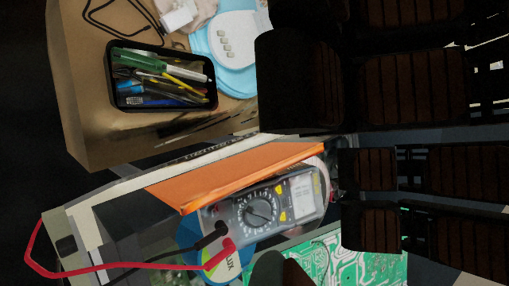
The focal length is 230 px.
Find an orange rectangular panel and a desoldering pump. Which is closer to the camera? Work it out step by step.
Orange rectangular panel: pixel (245, 171), depth: about 22.1 cm
Desoldering pump: pixel (129, 58), depth: about 35.9 cm
Compare the depths: 22.1 < 35.9
Answer: orange rectangular panel
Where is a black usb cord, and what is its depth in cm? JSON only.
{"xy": [85, 9], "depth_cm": 35.6}
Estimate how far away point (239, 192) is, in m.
0.218
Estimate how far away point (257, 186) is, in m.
0.225
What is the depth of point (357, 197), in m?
0.416
